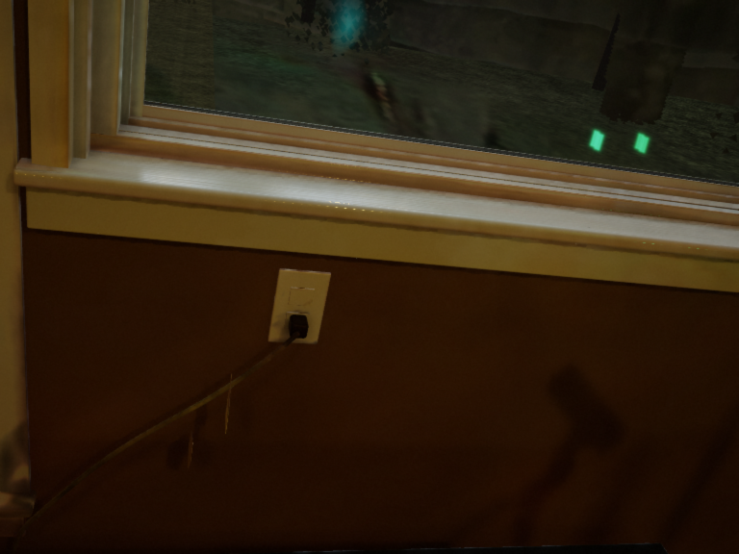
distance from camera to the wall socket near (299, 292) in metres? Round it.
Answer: ~0.97 m
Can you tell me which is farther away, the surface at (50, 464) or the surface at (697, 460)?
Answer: The surface at (697, 460)
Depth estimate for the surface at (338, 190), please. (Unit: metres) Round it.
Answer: ~0.92 m
